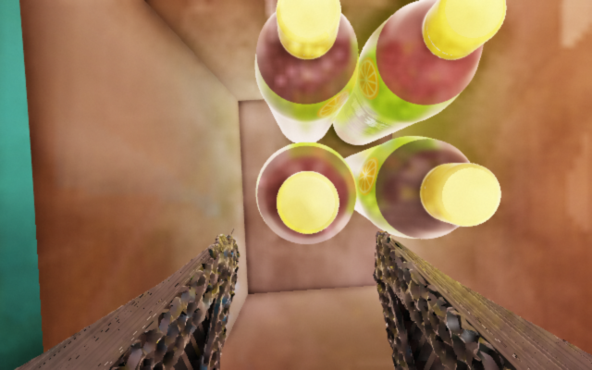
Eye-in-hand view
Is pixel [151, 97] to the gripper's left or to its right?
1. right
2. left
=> 2. left
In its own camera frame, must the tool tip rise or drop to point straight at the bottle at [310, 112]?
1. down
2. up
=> 2. up
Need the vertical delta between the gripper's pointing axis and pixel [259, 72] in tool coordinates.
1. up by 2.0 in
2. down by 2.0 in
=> 1. up by 2.0 in
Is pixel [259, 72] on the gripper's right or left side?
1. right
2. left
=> 2. left
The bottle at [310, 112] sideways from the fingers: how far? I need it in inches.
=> Right by 0.2 in.
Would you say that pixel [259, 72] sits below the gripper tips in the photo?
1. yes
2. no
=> 2. no
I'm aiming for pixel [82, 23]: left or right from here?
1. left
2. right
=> 1. left
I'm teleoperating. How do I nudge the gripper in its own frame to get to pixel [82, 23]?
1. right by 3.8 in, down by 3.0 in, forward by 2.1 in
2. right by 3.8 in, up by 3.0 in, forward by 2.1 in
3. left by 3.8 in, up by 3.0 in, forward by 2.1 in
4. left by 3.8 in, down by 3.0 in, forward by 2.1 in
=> 3. left by 3.8 in, up by 3.0 in, forward by 2.1 in
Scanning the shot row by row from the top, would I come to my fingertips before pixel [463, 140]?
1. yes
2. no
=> 2. no
